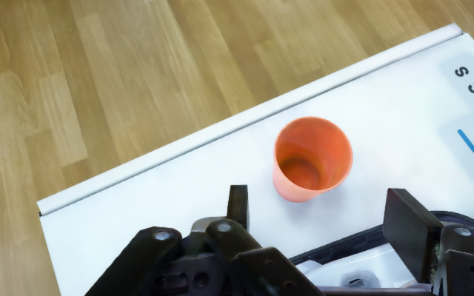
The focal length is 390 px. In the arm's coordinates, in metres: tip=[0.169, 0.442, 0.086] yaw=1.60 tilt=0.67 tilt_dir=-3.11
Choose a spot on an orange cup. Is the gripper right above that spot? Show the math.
Orange cup: at (309, 169)
Going straight down, the gripper lands at: (292, 232)
Offset right in the picture ≈ 0.011 m
Offset up in the picture ≈ 0.039 m
Picture right, in the arm's axes = (cos(yaw), sin(yaw)) = (cos(1.60), sin(1.60)) = (-0.029, 1.000)
Picture up, in the arm's axes = (-sin(yaw), cos(yaw)) = (-1.000, -0.029)
Move = offset right × picture right + offset up × picture up = 0.011 × (-0.029, 1.000) + 0.039 × (-1.000, -0.029) = (-0.039, 0.010) m
New position = tip + move = (0.169, 0.442) + (-0.039, 0.010) = (0.130, 0.452) m
Length of the move = √((-0.039)² + 0.010²) = 0.040 m
Lined up (within 0.02 m)? 0.040 ≥ 0.02, so no
